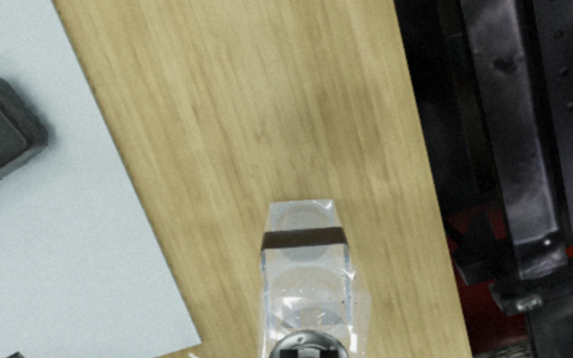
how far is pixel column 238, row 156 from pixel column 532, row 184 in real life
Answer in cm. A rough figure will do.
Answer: 23 centimetres
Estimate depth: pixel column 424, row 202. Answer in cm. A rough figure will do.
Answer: 34 centimetres
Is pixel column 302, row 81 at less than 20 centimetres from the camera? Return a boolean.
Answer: False
